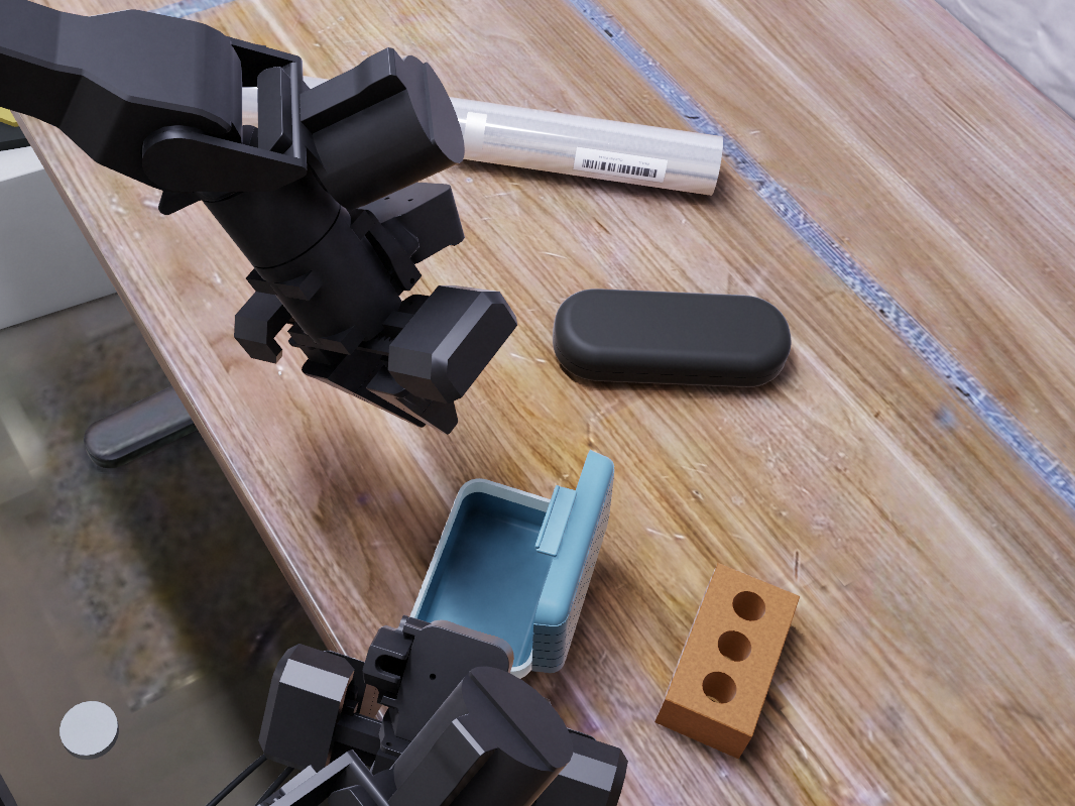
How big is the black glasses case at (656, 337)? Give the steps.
Actual span ≈ 16.1 cm
Edge pixels: (552, 333), (791, 343)
Apparent span = √((791 − 552)² + (343 − 333)²) = 239 px
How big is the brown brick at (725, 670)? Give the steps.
Actual span ≈ 10.3 cm
Edge pixels: (698, 741), (761, 580)
Apparent span = √((761 − 698)² + (741 − 580)²) = 173 px
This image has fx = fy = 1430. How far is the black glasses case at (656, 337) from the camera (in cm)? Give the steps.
Depth = focal length × actual span ÷ apparent span = 1430 × 16.1 ÷ 239 = 96.3 cm
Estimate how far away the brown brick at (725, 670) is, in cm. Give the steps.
Depth = focal length × actual span ÷ apparent span = 1430 × 10.3 ÷ 173 = 85.1 cm
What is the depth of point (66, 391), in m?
2.00
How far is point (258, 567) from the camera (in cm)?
186.0
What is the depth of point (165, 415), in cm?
195.1
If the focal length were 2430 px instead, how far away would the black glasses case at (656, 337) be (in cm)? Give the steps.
Depth = focal length × actual span ÷ apparent span = 2430 × 16.1 ÷ 239 = 163.7 cm
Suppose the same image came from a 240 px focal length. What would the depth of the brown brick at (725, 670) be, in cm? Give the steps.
Depth = focal length × actual span ÷ apparent span = 240 × 10.3 ÷ 173 = 14.3 cm
